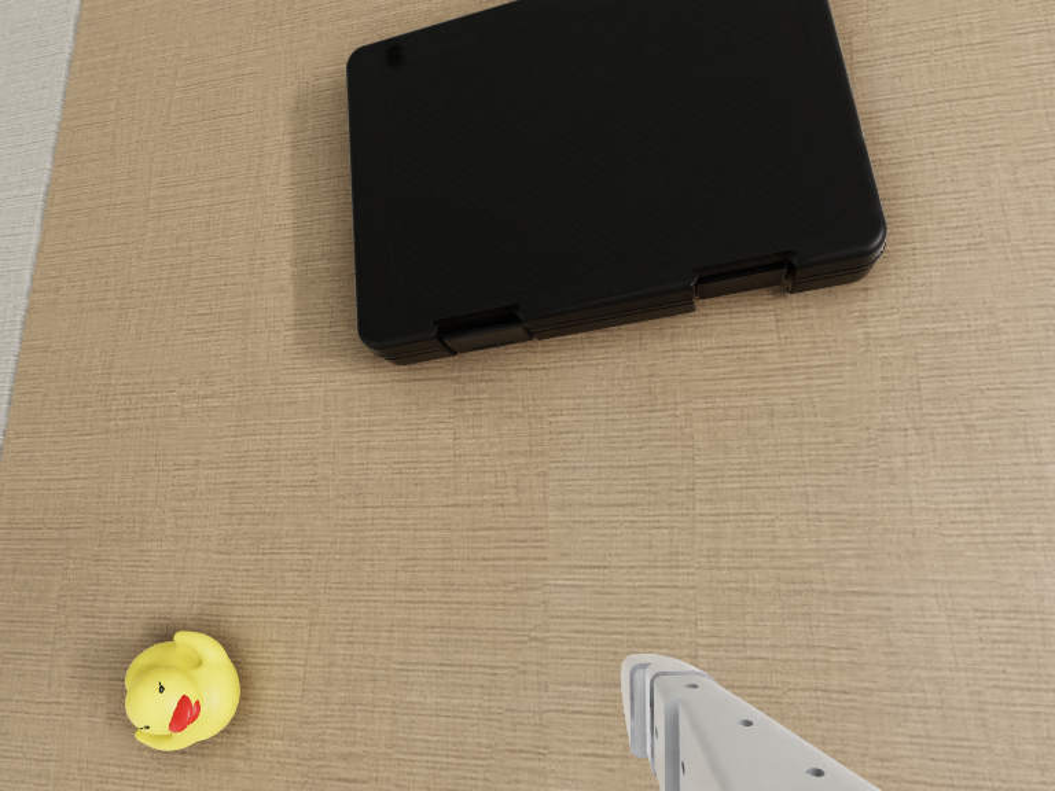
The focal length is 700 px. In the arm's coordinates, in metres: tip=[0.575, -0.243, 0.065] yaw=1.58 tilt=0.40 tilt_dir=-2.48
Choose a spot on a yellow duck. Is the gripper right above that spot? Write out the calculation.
Yellow duck: at (177, 707)
Where the gripper would land: (619, 621)
Error right in the picture ≈ -0.121 m
Error up in the picture ≈ -0.024 m
Picture right, in the arm's axes = (cos(yaw), sin(yaw)) = (cos(1.58), sin(1.58)) = (-0.009, 1.000)
Picture up, in the arm's axes = (-sin(yaw), cos(yaw)) = (-1.000, -0.009)
Move = error right × picture right + error up × picture up = -0.121 × (-0.009, 1.000) + (-0.024) × (-1.000, -0.009) = (0.025, -0.121) m
Goal = tip + move = (0.575, -0.243) + (0.025, -0.121) = (0.600, -0.364) m
Distance to move = √(0.025² + (-0.121)²) = 0.124 m
Lined up (within 0.02 m)? 0.124 ≥ 0.02, so no
